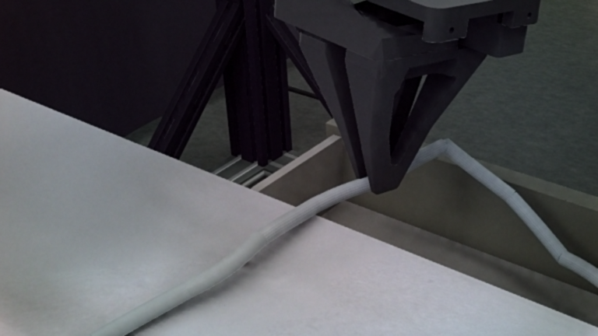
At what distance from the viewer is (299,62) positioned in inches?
62.48

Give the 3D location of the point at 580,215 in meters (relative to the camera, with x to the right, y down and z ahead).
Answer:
(0.142, 0.024, 0.488)

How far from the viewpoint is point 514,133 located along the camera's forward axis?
1808 mm

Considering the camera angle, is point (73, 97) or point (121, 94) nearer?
point (73, 97)

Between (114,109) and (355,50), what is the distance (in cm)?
142.1

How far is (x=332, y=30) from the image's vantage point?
398 millimetres

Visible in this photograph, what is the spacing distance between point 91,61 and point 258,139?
319 millimetres

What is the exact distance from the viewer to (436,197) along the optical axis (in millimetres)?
546

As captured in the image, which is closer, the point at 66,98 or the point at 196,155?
the point at 66,98

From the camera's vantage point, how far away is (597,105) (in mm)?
1888

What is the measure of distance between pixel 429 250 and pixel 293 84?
4.990 ft

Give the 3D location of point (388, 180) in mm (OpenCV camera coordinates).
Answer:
(40, 5, 437)

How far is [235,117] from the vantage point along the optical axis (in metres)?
1.716

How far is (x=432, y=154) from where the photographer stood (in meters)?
0.460

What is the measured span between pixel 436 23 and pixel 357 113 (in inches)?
2.67

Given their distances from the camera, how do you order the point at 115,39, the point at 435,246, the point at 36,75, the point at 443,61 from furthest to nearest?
1. the point at 115,39
2. the point at 36,75
3. the point at 435,246
4. the point at 443,61

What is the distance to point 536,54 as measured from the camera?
2113 millimetres
